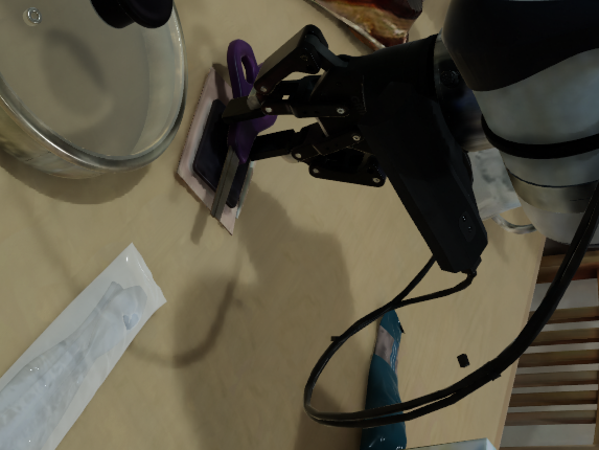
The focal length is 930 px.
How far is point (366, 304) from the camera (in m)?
0.891
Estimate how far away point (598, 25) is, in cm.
41.0
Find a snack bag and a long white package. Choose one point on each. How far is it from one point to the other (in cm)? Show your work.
Snack bag: at (371, 0), depth: about 97.5 cm
Long white package: at (64, 361), depth: about 51.2 cm
Gap across the image: about 35.2 cm
Depth gap = 97.5 - 51.2 = 46.3 cm
Distance = sqrt(gap across the image^2 + depth gap^2) = sqrt(35.2^2 + 46.3^2) = 58.2 cm
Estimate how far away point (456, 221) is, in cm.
59.0
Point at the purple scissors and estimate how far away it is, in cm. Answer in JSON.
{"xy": [239, 130], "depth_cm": 70.1}
